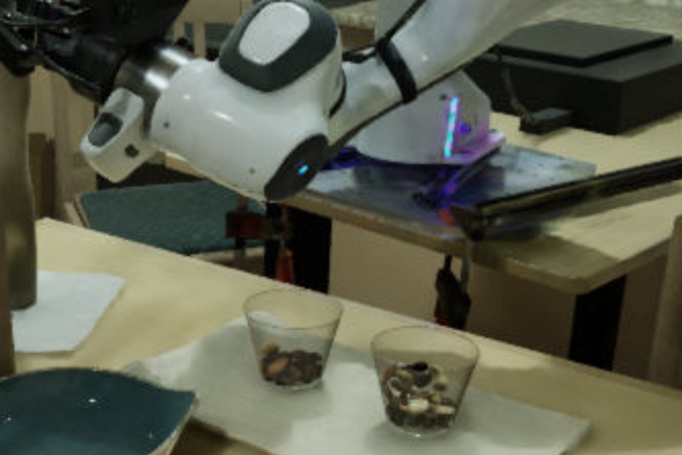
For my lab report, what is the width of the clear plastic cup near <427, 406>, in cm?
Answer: 7.1
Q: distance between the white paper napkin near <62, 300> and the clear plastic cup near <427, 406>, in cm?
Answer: 44.9
